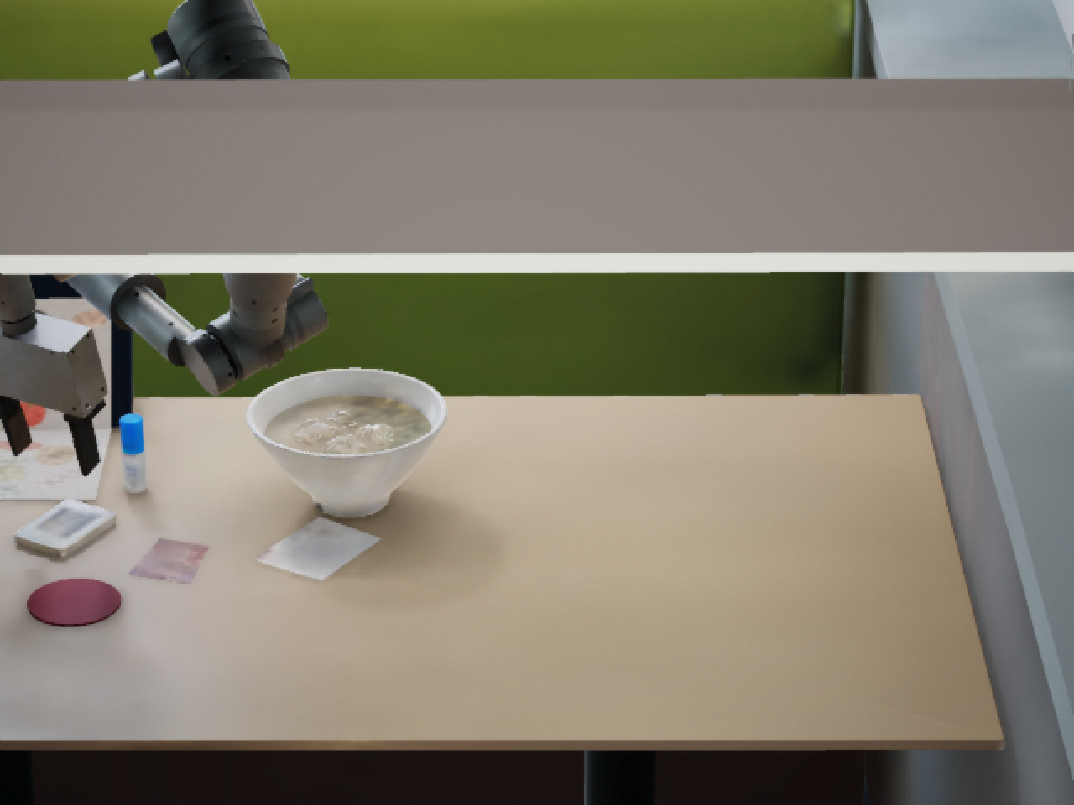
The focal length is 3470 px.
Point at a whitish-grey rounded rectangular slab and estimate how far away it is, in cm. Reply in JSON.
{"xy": [83, 527], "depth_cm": 355.9}
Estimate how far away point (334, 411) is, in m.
3.65
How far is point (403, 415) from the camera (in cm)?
363.8
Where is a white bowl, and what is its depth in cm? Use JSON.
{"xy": [336, 475], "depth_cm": 351.8}
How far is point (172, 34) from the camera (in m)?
2.84
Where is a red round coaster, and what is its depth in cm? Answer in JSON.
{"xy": [103, 599], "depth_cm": 343.9}
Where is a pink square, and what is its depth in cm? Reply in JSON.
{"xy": [178, 562], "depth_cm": 351.0}
